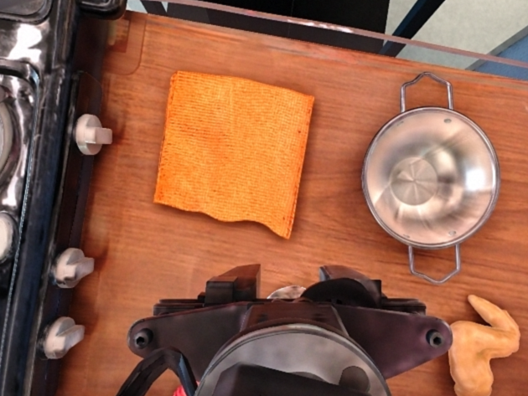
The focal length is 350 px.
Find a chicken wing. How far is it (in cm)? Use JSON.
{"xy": [473, 369], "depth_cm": 25.5}
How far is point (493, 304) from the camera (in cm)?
27.1
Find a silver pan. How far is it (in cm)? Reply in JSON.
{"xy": [430, 168], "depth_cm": 27.4}
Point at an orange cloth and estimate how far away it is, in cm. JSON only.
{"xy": [224, 140], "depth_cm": 25.7}
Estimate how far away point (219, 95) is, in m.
0.256
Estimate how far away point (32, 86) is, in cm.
21.7
